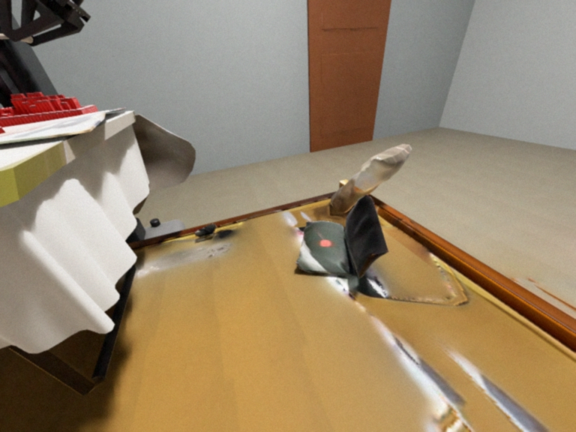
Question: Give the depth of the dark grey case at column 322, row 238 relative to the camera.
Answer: approximately 48.6 centimetres

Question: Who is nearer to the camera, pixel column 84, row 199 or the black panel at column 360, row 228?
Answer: pixel column 84, row 199

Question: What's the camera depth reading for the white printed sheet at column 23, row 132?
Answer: approximately 21.6 centimetres

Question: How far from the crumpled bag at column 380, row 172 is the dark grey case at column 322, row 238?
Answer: approximately 20.3 centimetres

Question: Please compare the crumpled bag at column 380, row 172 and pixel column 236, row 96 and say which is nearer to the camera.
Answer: the crumpled bag at column 380, row 172

